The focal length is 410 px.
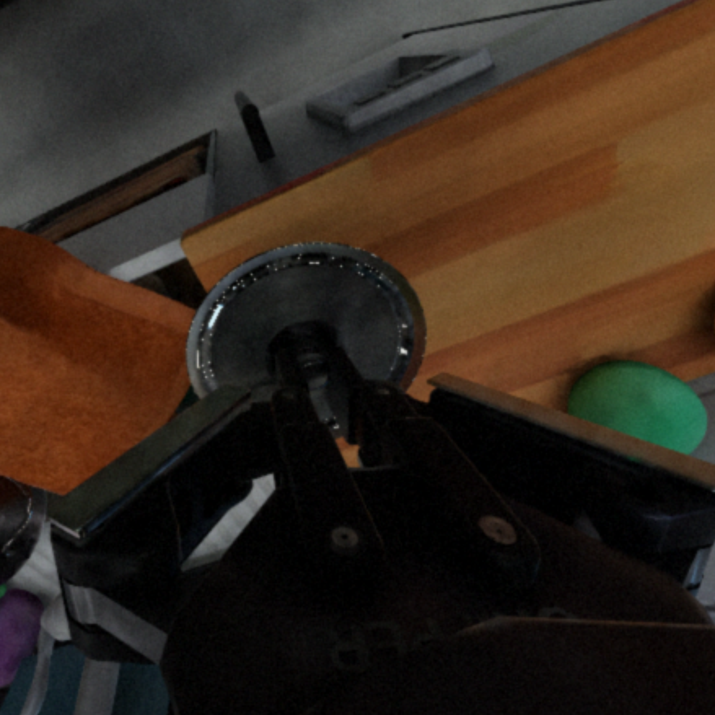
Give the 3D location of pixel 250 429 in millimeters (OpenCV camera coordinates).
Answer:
(-33, 18, 114)

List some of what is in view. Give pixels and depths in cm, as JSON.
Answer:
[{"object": "gray faucet spout", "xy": [98, 694], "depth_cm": 24.6}, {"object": "orange towel", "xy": [18, 406], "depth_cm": 19.0}, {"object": "gray faucet lever", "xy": [56, 616], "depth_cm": 27.4}]

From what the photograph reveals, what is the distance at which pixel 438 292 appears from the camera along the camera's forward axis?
0.861 feet

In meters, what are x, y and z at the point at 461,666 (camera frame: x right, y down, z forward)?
(0.007, 0.024, 0.040)

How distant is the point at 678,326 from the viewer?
13.18 inches

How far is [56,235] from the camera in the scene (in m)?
0.366

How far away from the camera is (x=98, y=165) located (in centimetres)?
59.6

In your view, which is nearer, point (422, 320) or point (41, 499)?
point (422, 320)

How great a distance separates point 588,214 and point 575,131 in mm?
49

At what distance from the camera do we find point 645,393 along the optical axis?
0.297 metres

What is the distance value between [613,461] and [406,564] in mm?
55

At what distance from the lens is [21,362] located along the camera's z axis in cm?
17.9

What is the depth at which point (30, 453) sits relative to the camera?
0.695 ft

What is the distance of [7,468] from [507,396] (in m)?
0.270

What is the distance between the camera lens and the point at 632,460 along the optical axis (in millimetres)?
107

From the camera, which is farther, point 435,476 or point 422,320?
point 422,320

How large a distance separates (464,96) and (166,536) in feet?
0.983

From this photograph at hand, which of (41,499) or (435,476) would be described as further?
(41,499)
